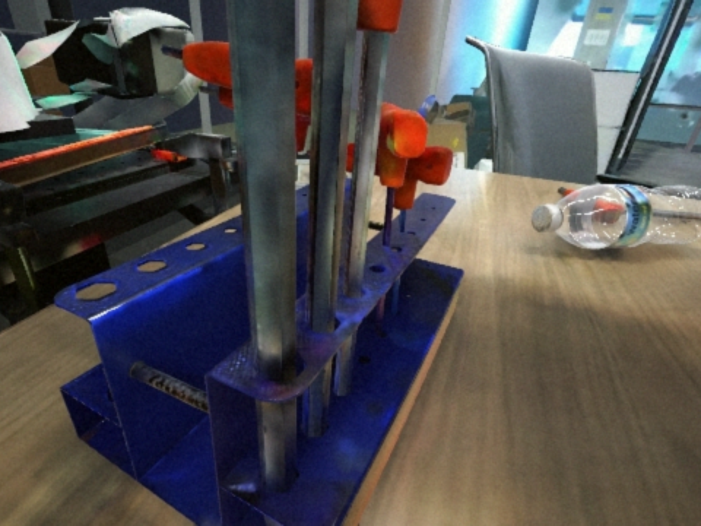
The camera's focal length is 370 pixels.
- What depth does the camera see the short hex key at (402, 140) at?
- 12.9 centimetres.
- what depth is the clear plastic bottle at (694, 206) at
- 37.8 centimetres.
- What is the depth value of the tall hex key at (371, 19)?
- 8.8 centimetres.
- How far off is the point at (286, 303) from whoever took this picture?
- 8.1 centimetres.
- Work out how far the tall hex key at (371, 19) is from the short hex key at (402, 140).
- 4.6 centimetres.
- How far into the scene is the point at (117, 325), counting from the camera?
- 11.5 centimetres.
- Say which is more distant from the camera: the point at (377, 447) or the point at (120, 139).
- The point at (120, 139).
- Work out how much farther the point at (155, 47) lies from the camera than the point at (260, 317) does.
- 39.2 centimetres.
